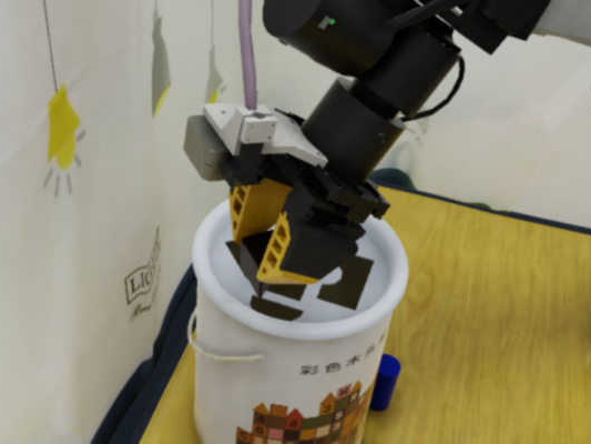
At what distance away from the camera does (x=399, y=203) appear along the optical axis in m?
1.08

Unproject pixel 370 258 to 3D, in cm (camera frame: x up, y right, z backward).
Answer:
(-3.1, 6.5, -68.5)

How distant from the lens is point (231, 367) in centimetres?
64.9

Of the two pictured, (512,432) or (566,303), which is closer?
(512,432)

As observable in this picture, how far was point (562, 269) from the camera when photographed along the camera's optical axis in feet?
3.33

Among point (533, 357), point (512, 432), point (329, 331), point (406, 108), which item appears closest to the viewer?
point (406, 108)

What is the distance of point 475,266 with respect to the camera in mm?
999

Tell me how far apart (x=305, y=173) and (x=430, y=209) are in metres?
0.59

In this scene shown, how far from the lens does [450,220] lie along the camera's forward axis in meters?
1.06

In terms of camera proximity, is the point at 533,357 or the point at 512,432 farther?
the point at 533,357

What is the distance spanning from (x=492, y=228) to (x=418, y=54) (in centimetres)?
61.8

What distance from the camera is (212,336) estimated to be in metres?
0.65

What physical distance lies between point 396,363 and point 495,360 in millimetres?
156

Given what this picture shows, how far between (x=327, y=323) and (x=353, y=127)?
0.17 meters

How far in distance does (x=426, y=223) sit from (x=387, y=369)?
318mm

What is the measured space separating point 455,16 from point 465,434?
1.584 ft

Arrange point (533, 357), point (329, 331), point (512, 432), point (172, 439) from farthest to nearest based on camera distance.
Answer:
1. point (533, 357)
2. point (512, 432)
3. point (172, 439)
4. point (329, 331)

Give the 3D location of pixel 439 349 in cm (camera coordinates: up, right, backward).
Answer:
(-14.2, 16.1, -88.8)

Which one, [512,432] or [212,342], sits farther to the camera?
[512,432]

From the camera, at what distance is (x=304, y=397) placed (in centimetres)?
64.8

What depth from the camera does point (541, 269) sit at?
100.9 cm

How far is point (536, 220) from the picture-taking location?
1.08 meters

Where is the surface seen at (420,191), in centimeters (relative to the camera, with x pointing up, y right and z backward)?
(4.3, 17.5, -110.7)
